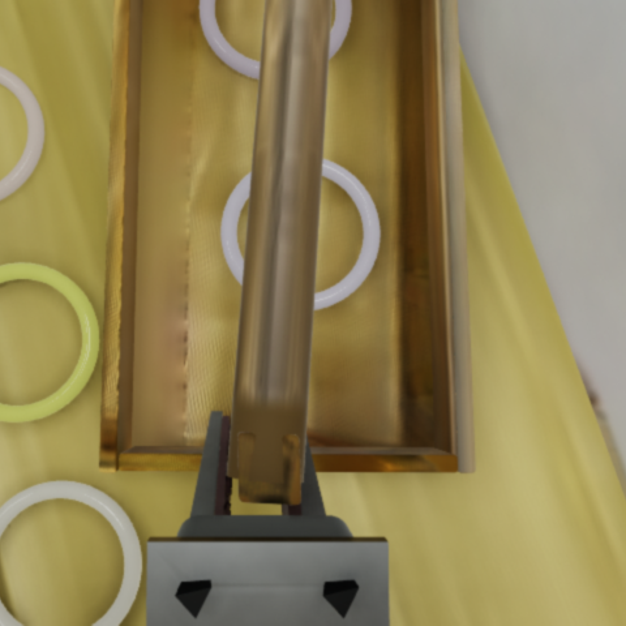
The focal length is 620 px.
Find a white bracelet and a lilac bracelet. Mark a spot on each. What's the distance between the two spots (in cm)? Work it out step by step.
White bracelet: pixel (94, 496), depth ≈ 27.1 cm
Lilac bracelet: pixel (217, 46), depth ≈ 29.0 cm
Difference across the image ≈ 21.1 cm
Depth difference = 29.0 - 27.1 = 1.9 cm
Straight-line distance = √(difference across the image² + depth difference²) = √(21.1² + 1.9²) = 21.2 cm
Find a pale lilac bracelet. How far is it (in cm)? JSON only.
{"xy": [320, 298], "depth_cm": 27.5}
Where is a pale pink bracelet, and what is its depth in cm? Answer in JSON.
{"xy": [30, 102], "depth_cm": 29.2}
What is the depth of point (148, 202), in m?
0.289
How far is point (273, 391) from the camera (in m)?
0.136
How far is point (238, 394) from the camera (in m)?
0.140
